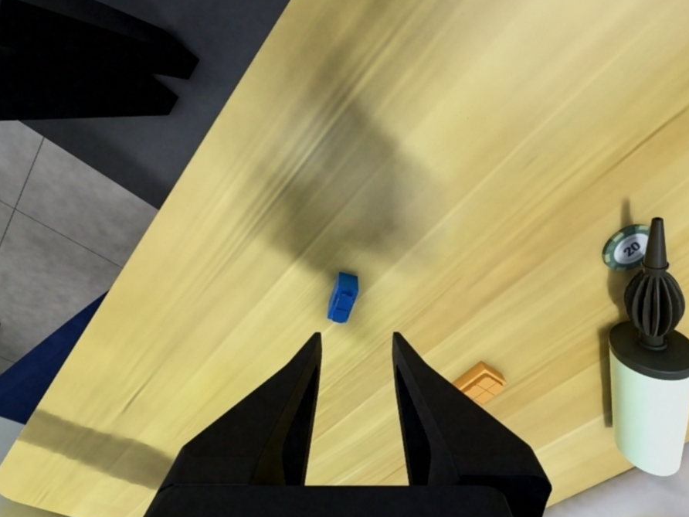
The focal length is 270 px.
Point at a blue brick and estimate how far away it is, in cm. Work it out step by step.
Position in the image: (344, 303)
Endpoints: (334, 322), (351, 274)
Size in the image = √((351 - 334)² + (322 - 274)²) = 51 px
Physical size ≈ 3.7 cm
Distance from the camera = focal length · physical size / size in the image = 270 · 3.7 / 51 = 19.6 cm
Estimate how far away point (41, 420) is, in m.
0.272
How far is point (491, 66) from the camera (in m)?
0.158
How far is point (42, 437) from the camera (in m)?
0.283
